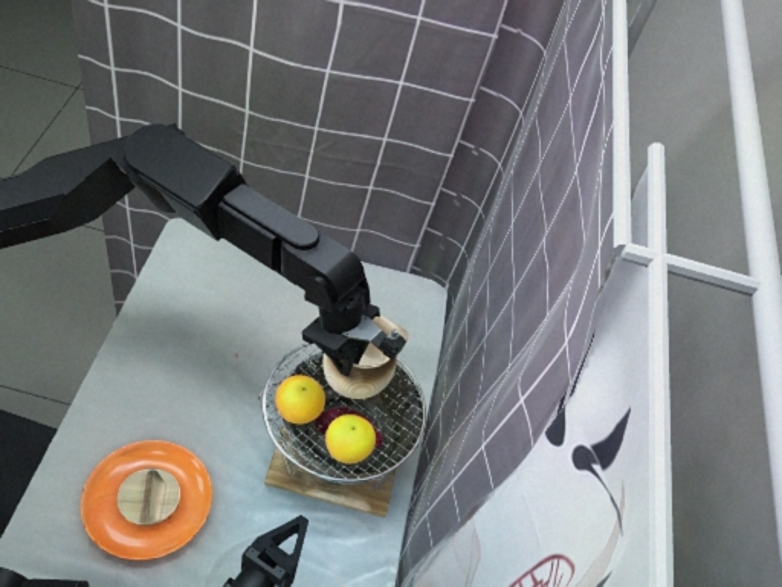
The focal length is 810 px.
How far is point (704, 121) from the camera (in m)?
1.662
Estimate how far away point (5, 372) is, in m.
2.200
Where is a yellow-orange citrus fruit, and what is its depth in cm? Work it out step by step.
Location: (345, 428)
Edge pixels: (325, 438), (375, 438)
Apparent size = 375 − 325 = 50 px
Real size ≈ 7.3 cm
Distance from the camera = focal length × real size ÷ apparent size = 810 × 7.3 ÷ 50 = 118.3 cm
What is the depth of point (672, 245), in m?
1.648
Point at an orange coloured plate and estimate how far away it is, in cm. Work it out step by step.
Location: (196, 508)
Edge pixels: (100, 547), (193, 454)
Apparent size = √((193 − 100)² + (547 − 454)²) = 132 px
Real size ≈ 19.9 cm
Distance from the camera = focal length × real size ÷ apparent size = 810 × 19.9 ÷ 132 = 122.1 cm
